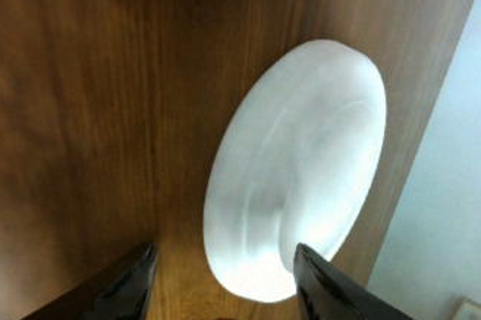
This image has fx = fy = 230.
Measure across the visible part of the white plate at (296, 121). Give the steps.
Real size ≈ 14.4 cm
Opposite edges: (237, 294), (347, 46)
Apparent size = √((347 - 237)² + (294 - 46)²) = 271 px
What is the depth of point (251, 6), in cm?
9.5
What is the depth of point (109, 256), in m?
0.090
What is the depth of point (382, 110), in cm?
16.8
